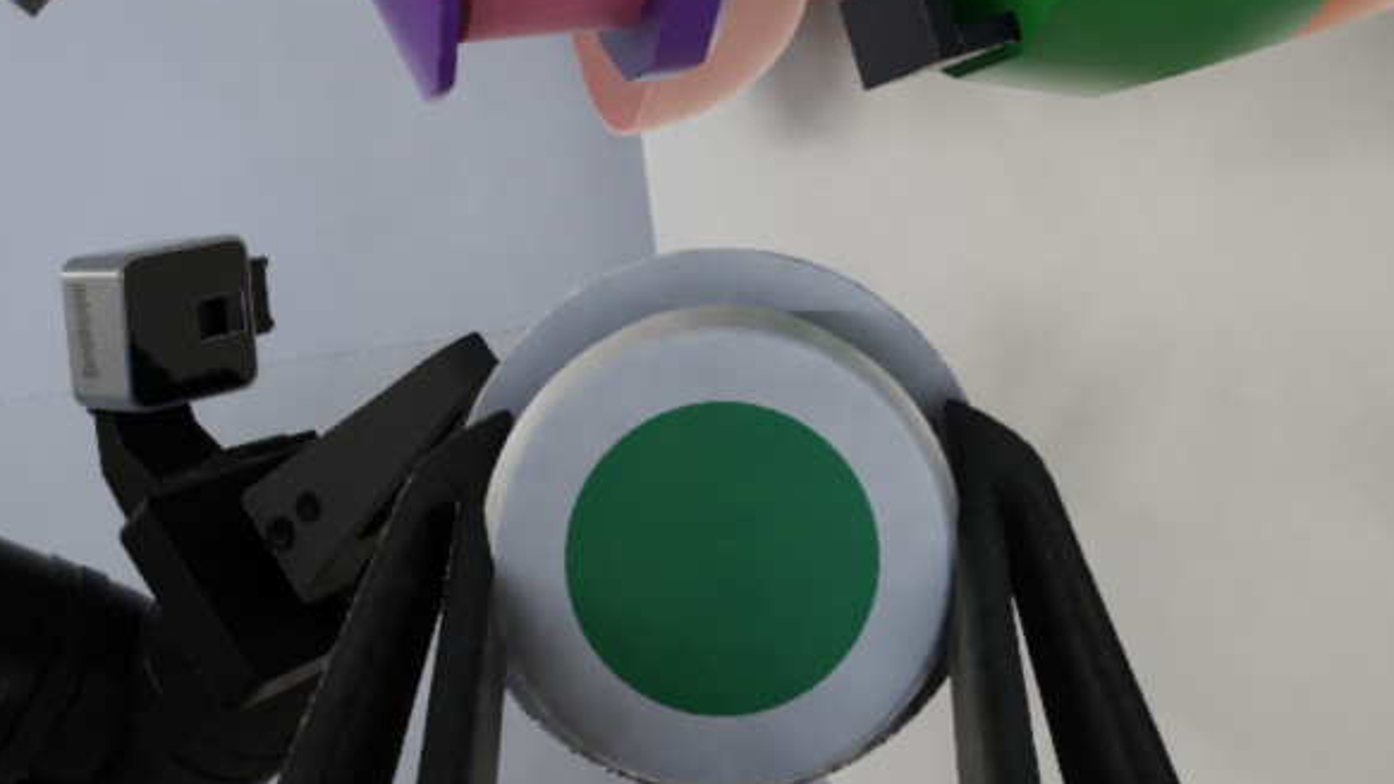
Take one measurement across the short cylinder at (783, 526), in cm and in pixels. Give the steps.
Physical size ≈ 3.6 cm
Endpoints: (485, 504), (956, 539)
Apparent size = sqrt((956 - 485)^2 + (539 - 504)^2) = 472 px
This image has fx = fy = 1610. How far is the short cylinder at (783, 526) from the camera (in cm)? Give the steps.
Distance = focal length * physical size / apparent size = 1610 * 3.6 / 472 = 12.3 cm
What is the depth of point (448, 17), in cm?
34.8
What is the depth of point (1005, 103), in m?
0.46
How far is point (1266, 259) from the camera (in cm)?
35.0
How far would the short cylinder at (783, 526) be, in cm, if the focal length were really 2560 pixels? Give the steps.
Distance = focal length * physical size / apparent size = 2560 * 3.6 / 472 = 19.5 cm
